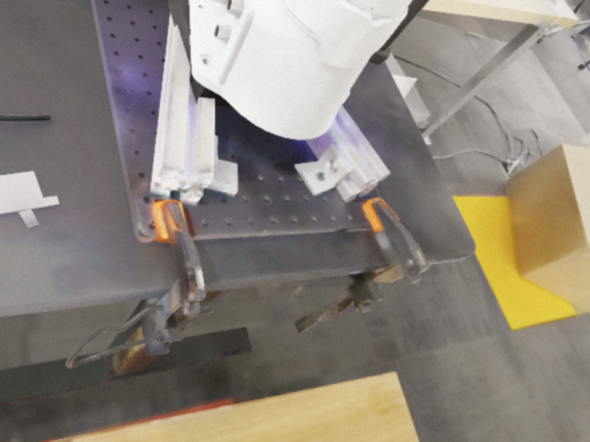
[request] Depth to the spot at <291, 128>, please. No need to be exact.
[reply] 18 in
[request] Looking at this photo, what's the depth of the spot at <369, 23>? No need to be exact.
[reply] 15 in
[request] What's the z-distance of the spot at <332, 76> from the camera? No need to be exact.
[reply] 17 in
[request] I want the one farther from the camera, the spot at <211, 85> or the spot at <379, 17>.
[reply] The spot at <211, 85>
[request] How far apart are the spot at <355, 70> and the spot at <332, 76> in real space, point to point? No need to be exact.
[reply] 1 in
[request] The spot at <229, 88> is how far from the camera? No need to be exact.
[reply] 18 in
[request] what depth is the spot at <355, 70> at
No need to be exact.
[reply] 17 in
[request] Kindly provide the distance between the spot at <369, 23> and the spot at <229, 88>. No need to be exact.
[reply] 6 in
